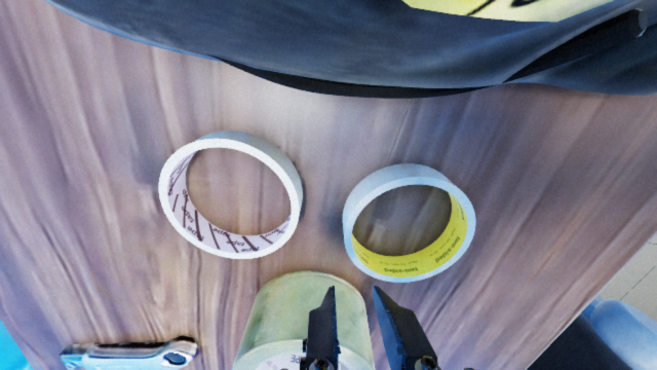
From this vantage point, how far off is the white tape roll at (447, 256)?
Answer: 18.3 cm or so.
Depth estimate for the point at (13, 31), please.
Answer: The point at (13, 31) sits about 13.7 cm away.
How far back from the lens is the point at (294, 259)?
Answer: That's 21.2 cm.
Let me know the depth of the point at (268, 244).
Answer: That's 18.2 cm.
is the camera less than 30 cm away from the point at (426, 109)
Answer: Yep
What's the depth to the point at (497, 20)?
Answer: 4.7 cm or so.
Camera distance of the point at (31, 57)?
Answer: Maybe 14.3 cm.
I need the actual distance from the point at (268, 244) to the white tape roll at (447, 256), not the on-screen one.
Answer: I'd say 14.1 cm.
